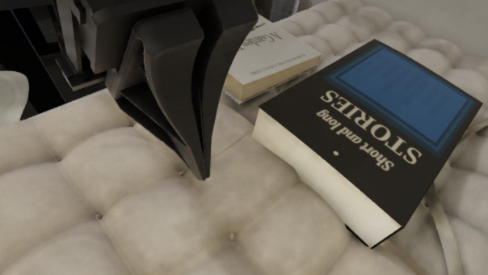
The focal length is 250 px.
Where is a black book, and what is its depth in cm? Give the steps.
Pixel: (346, 121)
Endpoints: (289, 88), (433, 180)
Size in pixels = √((433 - 289)² + (180 - 88)²) = 171 px
Physical size ≈ 13.8 cm
Distance = focal length · physical size / size in pixels = 250 · 13.8 / 171 = 20.2 cm
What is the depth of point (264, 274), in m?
0.175
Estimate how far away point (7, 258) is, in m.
0.169
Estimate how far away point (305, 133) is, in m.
0.202
